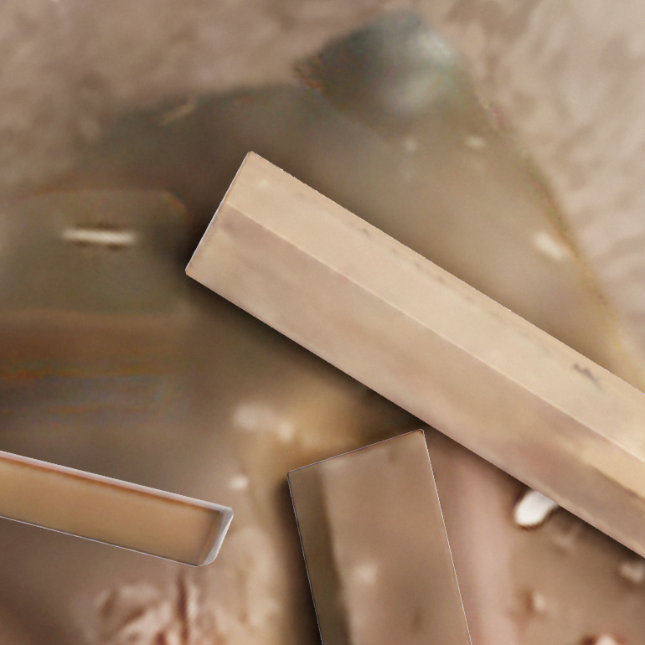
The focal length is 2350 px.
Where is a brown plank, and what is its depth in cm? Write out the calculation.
Location: (388, 540)
Edges: (306, 568), (447, 536)
Span in the image = sqrt((447 - 306)**2 + (568 - 536)**2) = 145 px
Physical span ~ 6.0 cm
Depth = focal length * physical span / span in the image = 2350 * 6.0 / 145 = 97.2 cm
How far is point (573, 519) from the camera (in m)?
0.975
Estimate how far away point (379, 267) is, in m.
0.927
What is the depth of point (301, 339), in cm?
96.0
